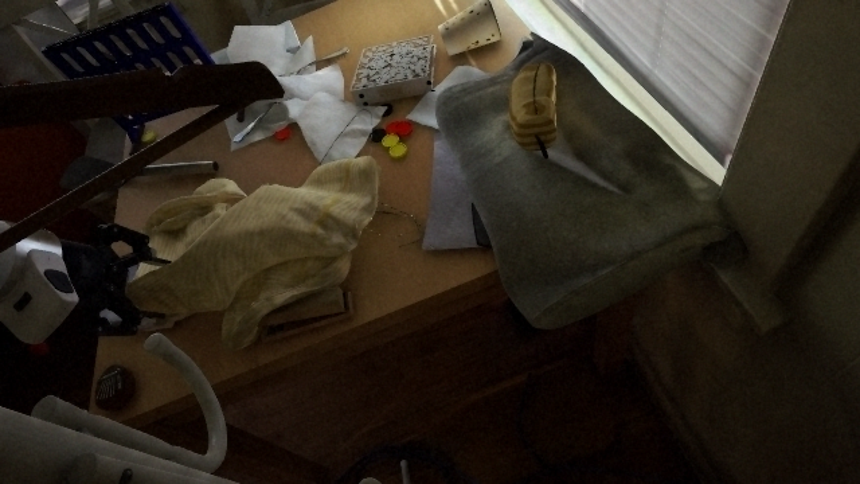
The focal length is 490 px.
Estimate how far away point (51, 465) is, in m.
0.247
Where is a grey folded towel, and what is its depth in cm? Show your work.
Pixel: (609, 168)
Edges: (478, 212), (661, 137)
Apparent size = sqrt((661 - 478)**2 + (212 - 137)**2) = 198 px
Actual size ~ 26.5 cm
Distance = focal length * actual size / apparent size = 490 * 26.5 / 198 = 65.6 cm
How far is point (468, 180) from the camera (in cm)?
72.8
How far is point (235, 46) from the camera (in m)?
1.039
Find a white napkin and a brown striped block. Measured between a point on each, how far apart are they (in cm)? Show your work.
White napkin: at (268, 53), depth ~ 107.4 cm
Brown striped block: at (523, 108), depth ~ 64.6 cm
Offset in the image plane ~ 53.6 cm
Depth offset = 107.4 - 64.6 = 42.8 cm
Distance = sqrt(offset in the image plane**2 + depth offset**2) = sqrt(53.6**2 + 42.8**2) = 68.6 cm
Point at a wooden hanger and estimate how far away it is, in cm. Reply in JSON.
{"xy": [237, 79], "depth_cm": 29.3}
